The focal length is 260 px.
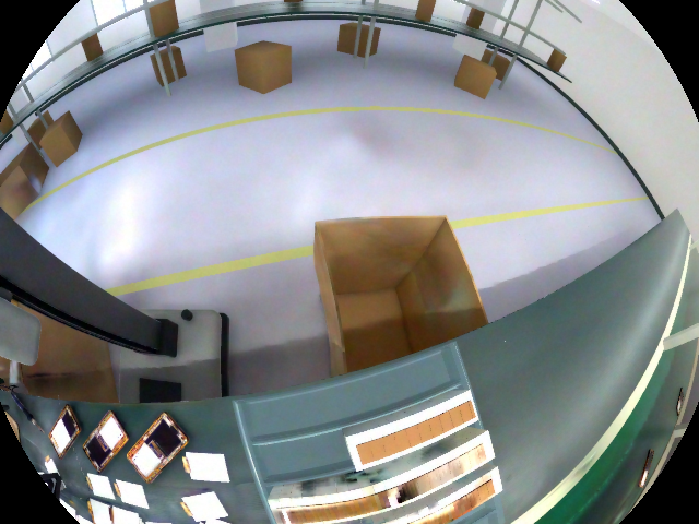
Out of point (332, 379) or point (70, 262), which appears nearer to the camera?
point (332, 379)

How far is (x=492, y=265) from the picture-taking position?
132.2 centimetres

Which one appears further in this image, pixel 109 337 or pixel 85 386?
pixel 85 386

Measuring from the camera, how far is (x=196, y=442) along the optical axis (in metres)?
0.243

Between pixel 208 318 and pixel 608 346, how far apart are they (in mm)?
1216

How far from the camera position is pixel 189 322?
0.814 meters

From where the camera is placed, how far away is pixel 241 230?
1.246 metres

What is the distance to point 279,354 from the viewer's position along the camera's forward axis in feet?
3.290

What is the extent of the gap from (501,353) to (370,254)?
1.827 ft

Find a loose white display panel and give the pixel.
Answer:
(196, 464)

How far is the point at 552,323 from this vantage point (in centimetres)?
37.9

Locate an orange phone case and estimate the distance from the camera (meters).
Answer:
(113, 432), 0.209 meters

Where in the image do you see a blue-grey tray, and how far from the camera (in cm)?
(308, 420), 28.1 cm

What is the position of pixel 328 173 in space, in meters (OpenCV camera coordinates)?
(-0.128, -0.533, 1.488)

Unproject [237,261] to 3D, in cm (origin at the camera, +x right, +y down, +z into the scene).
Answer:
(-53.8, -0.3, 116.8)

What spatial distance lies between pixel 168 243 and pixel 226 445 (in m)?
1.269

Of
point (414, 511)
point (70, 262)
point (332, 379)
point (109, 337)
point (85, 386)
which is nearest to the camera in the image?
point (414, 511)

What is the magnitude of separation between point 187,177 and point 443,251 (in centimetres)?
155.9

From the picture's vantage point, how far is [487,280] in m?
1.276

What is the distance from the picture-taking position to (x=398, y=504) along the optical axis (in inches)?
7.55
